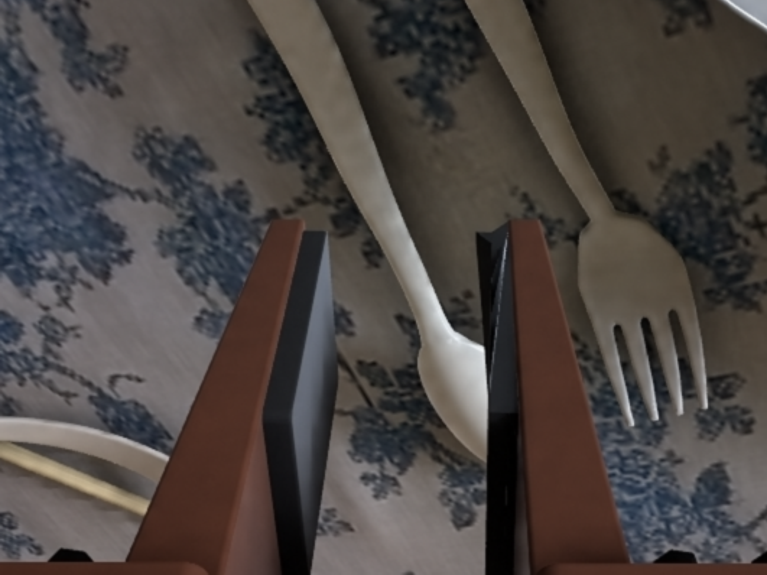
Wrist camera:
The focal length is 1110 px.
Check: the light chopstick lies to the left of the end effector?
yes
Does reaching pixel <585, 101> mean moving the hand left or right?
right
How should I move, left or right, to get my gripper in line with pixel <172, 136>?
left
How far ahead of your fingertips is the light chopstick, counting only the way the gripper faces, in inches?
approx. 4.9 inches
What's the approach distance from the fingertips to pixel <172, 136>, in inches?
approx. 4.5 inches
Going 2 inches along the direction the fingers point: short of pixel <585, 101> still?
yes
